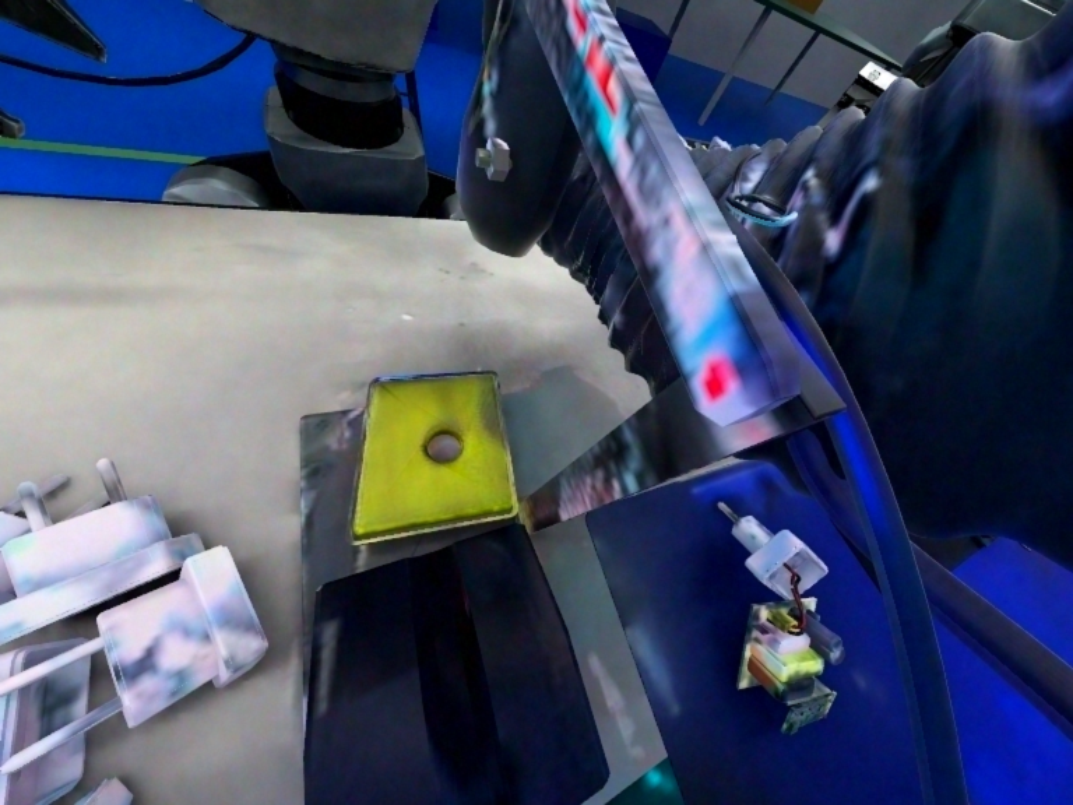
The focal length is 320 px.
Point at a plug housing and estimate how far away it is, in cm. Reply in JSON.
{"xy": [140, 656], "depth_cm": 9.8}
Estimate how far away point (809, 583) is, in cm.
17.5
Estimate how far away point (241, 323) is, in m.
0.184
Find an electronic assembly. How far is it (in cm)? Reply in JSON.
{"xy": [774, 663], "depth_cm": 15.2}
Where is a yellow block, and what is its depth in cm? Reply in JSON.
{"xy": [396, 425], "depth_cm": 15.0}
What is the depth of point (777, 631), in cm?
15.9
